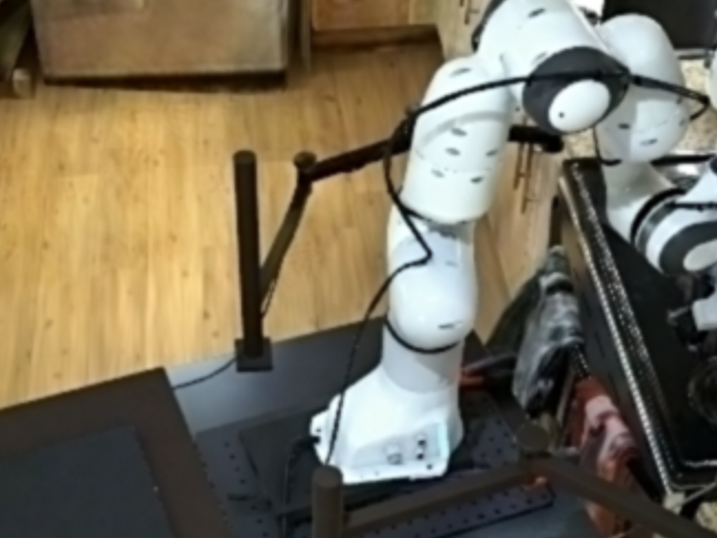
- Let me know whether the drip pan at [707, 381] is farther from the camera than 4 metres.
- No.
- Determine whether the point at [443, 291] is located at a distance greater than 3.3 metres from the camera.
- No.
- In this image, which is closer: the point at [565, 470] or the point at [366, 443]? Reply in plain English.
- Closer: the point at [565, 470]
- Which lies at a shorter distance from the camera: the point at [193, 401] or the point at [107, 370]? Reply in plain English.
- The closer one is the point at [193, 401].
